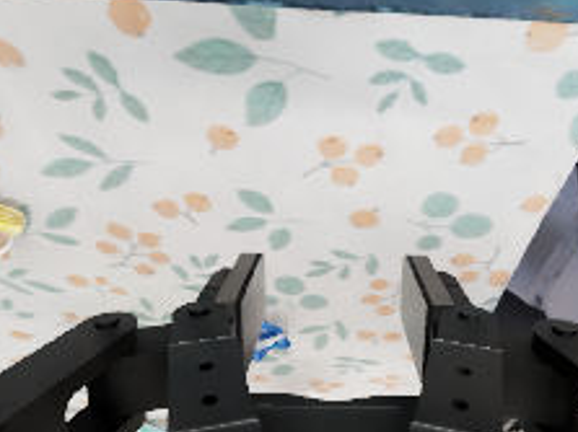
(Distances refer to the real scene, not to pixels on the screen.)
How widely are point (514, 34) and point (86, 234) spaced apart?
0.375m

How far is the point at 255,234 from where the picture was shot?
439 millimetres

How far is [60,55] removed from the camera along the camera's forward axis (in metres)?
0.316

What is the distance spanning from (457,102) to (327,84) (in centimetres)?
8.3

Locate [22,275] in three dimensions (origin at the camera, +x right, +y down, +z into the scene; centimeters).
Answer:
(-26.4, 5.9, 52.6)

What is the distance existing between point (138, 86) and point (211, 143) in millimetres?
61

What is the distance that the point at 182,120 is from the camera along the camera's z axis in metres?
0.347

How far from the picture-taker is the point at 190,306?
0.114 metres

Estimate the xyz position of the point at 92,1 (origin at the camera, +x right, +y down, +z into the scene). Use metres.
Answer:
(-0.107, -0.119, 0.286)

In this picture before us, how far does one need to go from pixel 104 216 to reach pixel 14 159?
0.261 feet

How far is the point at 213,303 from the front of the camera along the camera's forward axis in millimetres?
118

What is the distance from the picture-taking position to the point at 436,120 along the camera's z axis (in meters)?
0.326

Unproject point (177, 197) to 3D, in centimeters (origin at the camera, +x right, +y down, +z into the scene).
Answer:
(-8.7, -1.5, 41.1)

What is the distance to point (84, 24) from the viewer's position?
0.298m

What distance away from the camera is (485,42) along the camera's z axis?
280 mm

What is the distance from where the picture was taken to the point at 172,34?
0.297 metres

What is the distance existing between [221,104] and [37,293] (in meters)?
0.346
